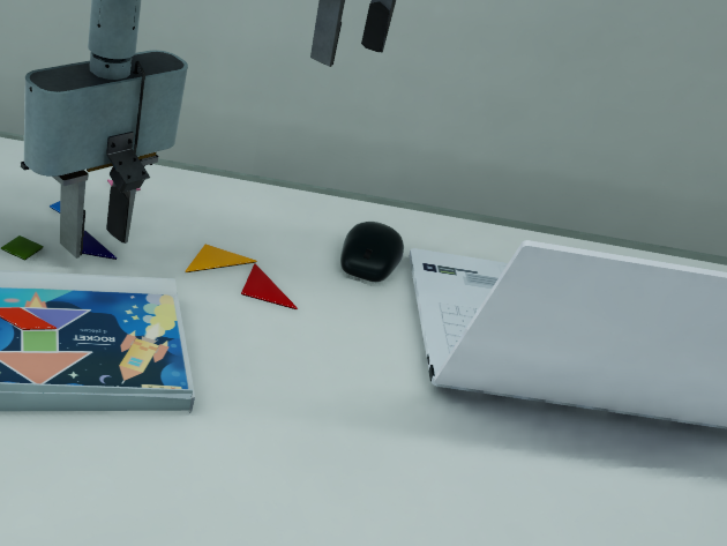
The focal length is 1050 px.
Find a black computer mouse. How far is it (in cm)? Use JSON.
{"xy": [369, 245], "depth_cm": 111.3}
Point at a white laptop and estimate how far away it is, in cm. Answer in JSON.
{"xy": [674, 323], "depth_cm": 83.5}
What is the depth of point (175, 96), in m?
0.979
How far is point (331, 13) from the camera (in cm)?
115.4
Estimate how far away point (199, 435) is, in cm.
87.1
